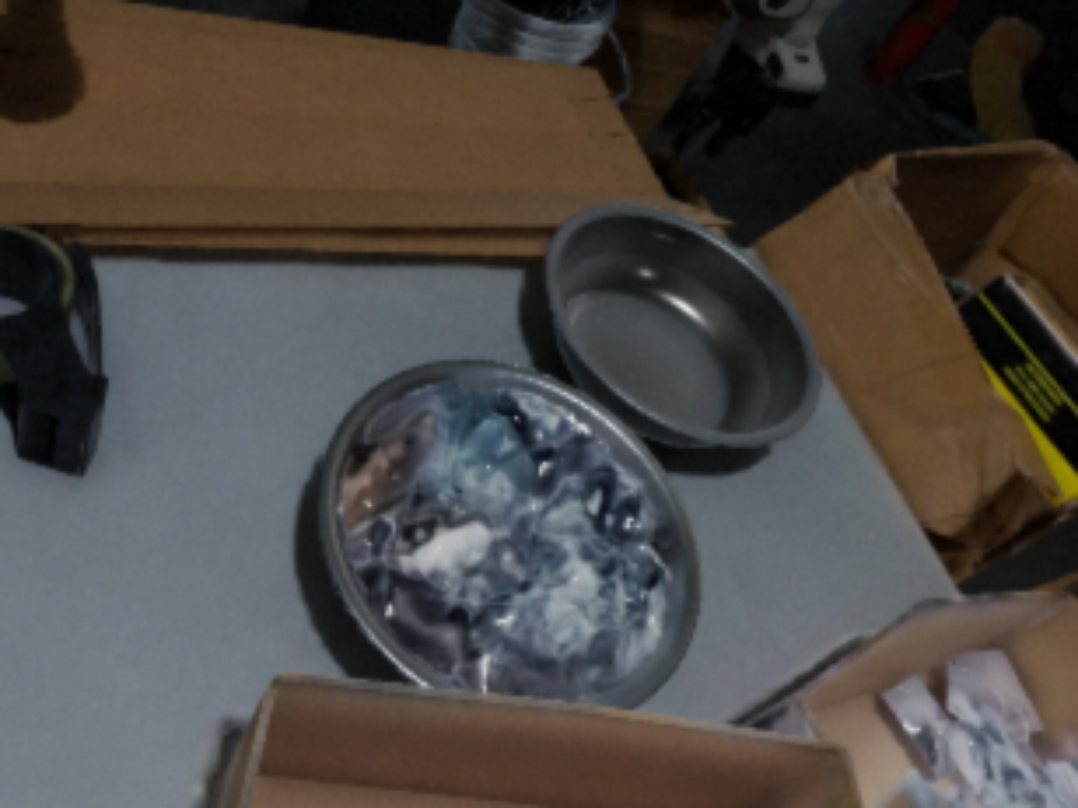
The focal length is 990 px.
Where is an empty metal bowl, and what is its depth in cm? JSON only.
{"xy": [656, 320], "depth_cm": 91.0}
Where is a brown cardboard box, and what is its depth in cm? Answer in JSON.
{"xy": [96, 96], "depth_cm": 84.4}
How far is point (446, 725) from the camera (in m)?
0.497
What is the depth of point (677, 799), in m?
0.581
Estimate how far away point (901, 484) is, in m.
0.893
